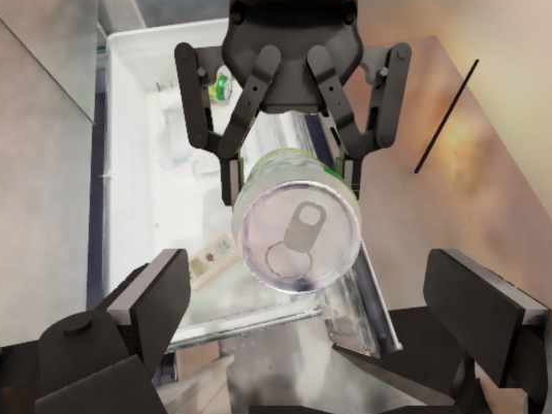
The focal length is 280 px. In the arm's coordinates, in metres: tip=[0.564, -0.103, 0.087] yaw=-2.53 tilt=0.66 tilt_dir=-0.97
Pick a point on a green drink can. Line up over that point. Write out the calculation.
Green drink can: at (301, 203)
Where the gripper would land: (299, 276)
Offset right in the picture ≈ 0.000 m
Offset up in the picture ≈ 0.028 m
Picture right, in the arm's axes = (cos(yaw), sin(yaw)) = (cos(-2.53), sin(-2.53)) = (-0.819, -0.574)
Picture up, in the arm's axes = (-sin(yaw), cos(yaw)) = (0.574, -0.819)
Move = offset right * picture right + offset up * picture up = 0.000 * (-0.819, -0.574) + 0.028 * (0.574, -0.819) = (0.016, -0.023) m
Target = tip + move = (0.564, -0.103) + (0.016, -0.023) = (0.580, -0.126) m
Length of the move = sqrt(0.016^2 + (-0.023)^2) = 0.028 m
Already lined up (within 0.02 m)? 0.028 >= 0.02, so no
